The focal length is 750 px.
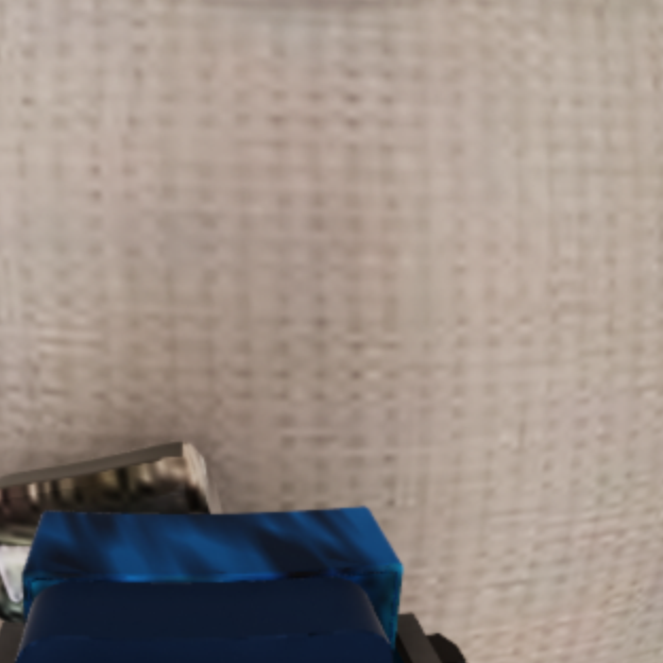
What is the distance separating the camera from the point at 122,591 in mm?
116

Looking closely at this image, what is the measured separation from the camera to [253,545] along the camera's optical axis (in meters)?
0.133

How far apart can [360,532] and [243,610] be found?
1.27 inches

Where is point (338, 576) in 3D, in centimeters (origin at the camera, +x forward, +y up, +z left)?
(12.7, -4.3, -0.3)

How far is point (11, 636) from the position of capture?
0.408ft

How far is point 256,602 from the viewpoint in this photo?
117 mm

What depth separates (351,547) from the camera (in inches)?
5.29

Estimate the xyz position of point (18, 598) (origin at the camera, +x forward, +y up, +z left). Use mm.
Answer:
(203, -85, 88)

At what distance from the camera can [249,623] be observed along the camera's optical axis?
0.365ft

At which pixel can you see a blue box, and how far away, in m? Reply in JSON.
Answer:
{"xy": [287, 655], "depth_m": 0.110}

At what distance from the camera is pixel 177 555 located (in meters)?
0.127

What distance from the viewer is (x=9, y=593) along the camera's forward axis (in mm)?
202
